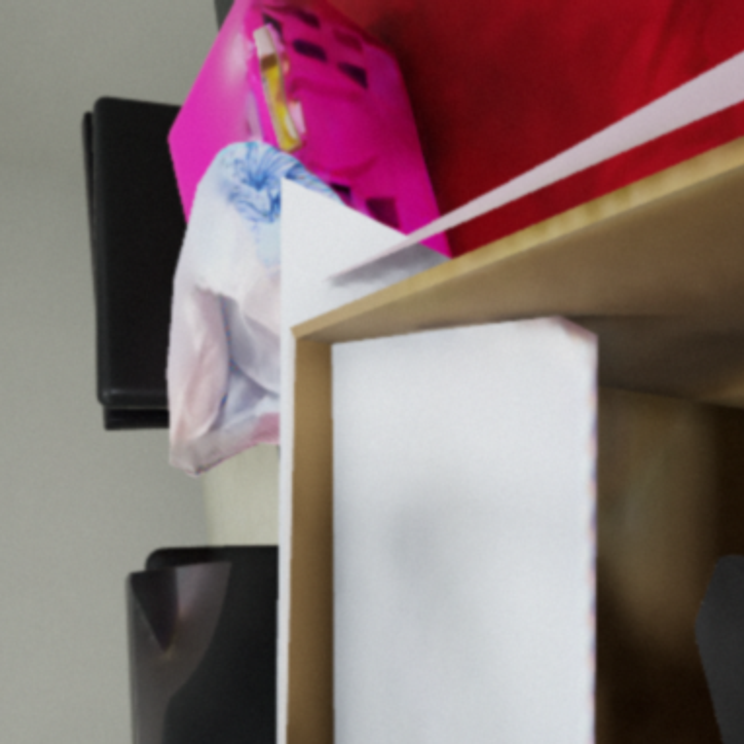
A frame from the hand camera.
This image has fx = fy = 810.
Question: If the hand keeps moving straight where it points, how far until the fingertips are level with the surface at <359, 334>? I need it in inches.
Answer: 1.8

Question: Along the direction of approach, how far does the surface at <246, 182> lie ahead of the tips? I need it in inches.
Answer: 12.8

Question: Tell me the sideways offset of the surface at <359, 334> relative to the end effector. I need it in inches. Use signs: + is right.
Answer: 0.2

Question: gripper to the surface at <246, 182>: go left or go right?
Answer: left

